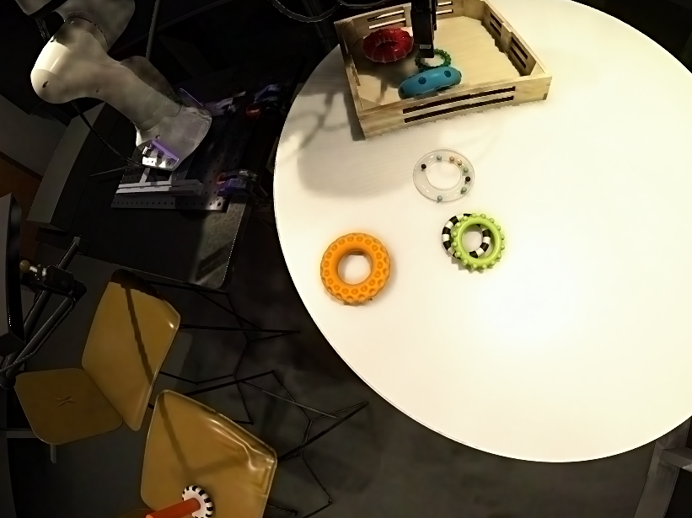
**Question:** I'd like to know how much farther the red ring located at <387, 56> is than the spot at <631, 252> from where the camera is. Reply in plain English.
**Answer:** Close to 18.0 cm.

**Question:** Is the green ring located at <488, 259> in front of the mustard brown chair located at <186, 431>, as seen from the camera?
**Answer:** yes

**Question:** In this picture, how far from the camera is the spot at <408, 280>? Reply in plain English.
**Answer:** Estimated at 39.4 cm.

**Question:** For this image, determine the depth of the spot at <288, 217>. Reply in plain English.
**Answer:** Looks like 46.9 cm.

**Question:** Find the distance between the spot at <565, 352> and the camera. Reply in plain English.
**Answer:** About 31.3 cm from the camera.

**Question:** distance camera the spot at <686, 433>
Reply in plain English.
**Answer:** Close to 81.1 cm.

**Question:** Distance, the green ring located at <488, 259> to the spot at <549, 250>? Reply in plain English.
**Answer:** About 8.5 cm, straight-line.

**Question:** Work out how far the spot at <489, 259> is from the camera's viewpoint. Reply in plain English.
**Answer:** Approximately 36.1 cm.

